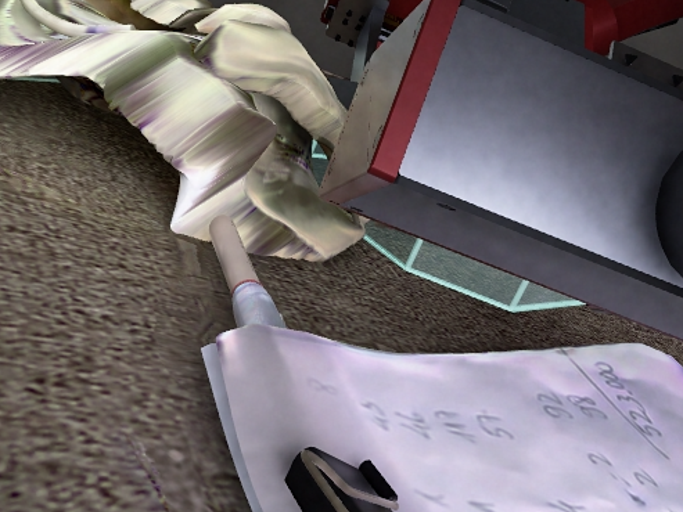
(1) Depth estimate for the pen at (229, 245), please.
Solution: Its depth is about 325 mm.
(2) Depth estimate for the spot at pixel (480, 35), please.
Solution: Its depth is about 212 mm.
(3) Depth estimate for the spot at pixel (290, 475), please.
Solution: Its depth is about 218 mm.
(4) Depth estimate for the spot at pixel (439, 327), please.
Solution: Its depth is about 362 mm.
(5) Depth estimate for the spot at pixel (175, 17), please.
Solution: Its depth is about 378 mm.
